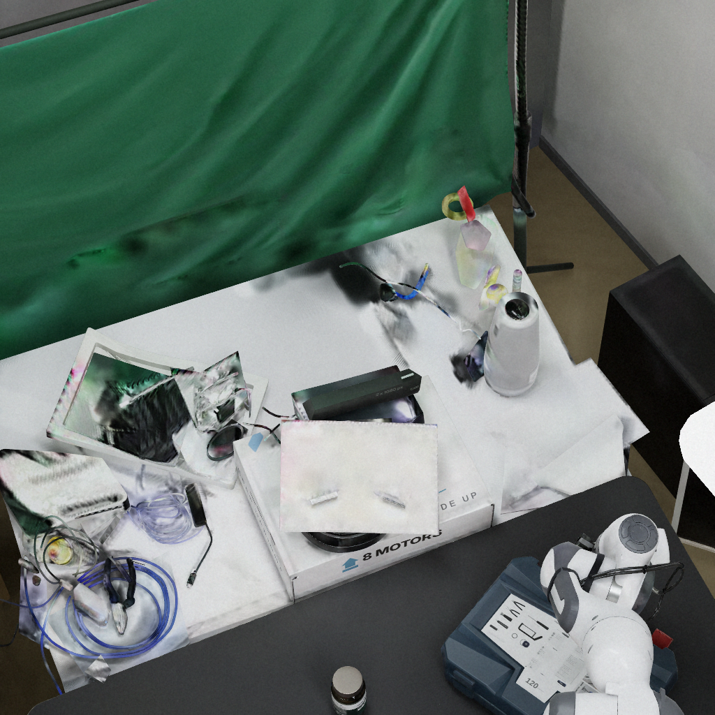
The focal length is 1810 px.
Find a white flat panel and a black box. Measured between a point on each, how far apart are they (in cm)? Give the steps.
White flat panel: pixel (359, 463), depth: about 344.9 cm
Black box: pixel (326, 401), depth: about 346.5 cm
Gap in the image plane: about 13.4 cm
Depth gap = 346.5 - 344.9 = 1.6 cm
Total distance = sqrt(gap in the image plane^2 + depth gap^2) = sqrt(13.4^2 + 1.6^2) = 13.5 cm
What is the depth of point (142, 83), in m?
3.46
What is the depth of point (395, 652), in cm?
343.4
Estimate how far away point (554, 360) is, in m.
3.82
